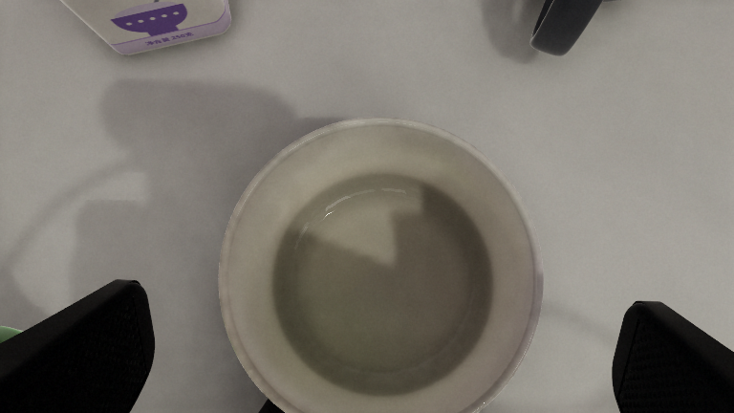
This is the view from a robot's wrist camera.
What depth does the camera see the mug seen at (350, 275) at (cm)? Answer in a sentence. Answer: The camera is 22.0 cm from the mug seen at (350, 275).
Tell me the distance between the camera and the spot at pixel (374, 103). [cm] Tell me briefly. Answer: 23.8 cm.
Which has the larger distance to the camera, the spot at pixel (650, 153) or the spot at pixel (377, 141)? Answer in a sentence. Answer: I'd go with the spot at pixel (650, 153).
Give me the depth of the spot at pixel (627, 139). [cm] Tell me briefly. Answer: Depth: 23.1 cm.
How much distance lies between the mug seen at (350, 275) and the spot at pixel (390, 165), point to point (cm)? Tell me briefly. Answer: Best guess: 5.0 cm.
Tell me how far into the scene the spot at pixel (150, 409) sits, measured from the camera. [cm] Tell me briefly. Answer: Around 21.9 cm.
